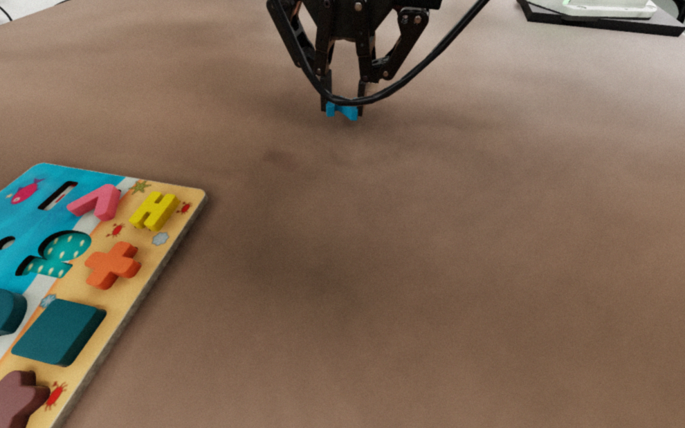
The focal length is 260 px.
From the lens, the spot at pixel (468, 0) is about 58.3 centimetres away.
The spot at pixel (349, 188) is at a depth of 24.3 centimetres.
Measured point to point, the spot at pixel (580, 252) and the spot at pixel (349, 188) are 19.4 centimetres apart.
The spot at pixel (674, 90) lies at roughly 36.3 centimetres from the camera.
By my estimate, the spot at pixel (349, 391) is 15.1 centimetres from the camera.
The distance from the spot at pixel (324, 284) to the spot at pixel (674, 90) is 55.4 centimetres.
The spot at pixel (551, 119) is more remote from the camera than the spot at pixel (580, 252) by 10.7 centimetres.
From the spot at pixel (349, 391) to the spot at pixel (551, 119) it is 37.2 centimetres.
